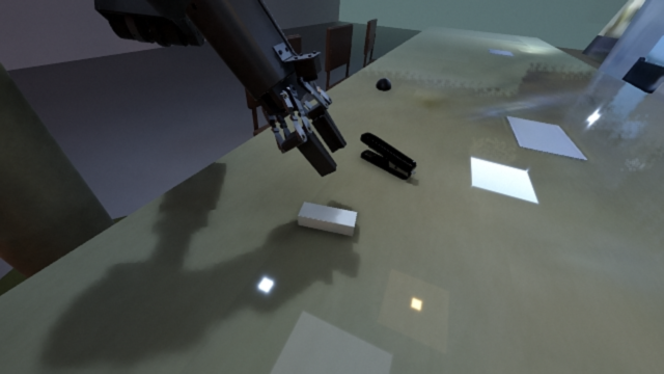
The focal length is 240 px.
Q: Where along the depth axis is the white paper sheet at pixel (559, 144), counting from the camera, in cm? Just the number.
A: 61.6
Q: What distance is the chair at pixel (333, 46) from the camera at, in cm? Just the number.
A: 169.6
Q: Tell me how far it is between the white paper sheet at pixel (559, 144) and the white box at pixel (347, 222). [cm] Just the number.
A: 63.9
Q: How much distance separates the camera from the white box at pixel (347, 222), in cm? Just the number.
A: 33.4
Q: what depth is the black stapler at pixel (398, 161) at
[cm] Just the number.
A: 44.7
